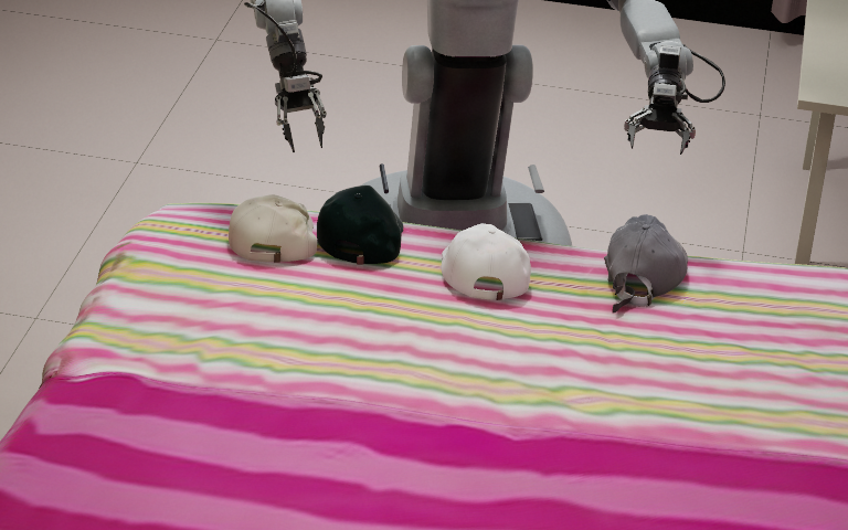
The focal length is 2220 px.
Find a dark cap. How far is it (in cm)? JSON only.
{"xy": [361, 220], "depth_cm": 446.5}
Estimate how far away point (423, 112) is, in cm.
485.4
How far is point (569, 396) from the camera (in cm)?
408.9
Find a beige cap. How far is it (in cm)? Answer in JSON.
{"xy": [295, 222], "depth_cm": 445.2}
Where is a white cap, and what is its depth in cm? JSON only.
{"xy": [460, 256], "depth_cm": 437.3}
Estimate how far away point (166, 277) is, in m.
4.374
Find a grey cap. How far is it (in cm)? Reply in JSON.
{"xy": [646, 253], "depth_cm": 440.2}
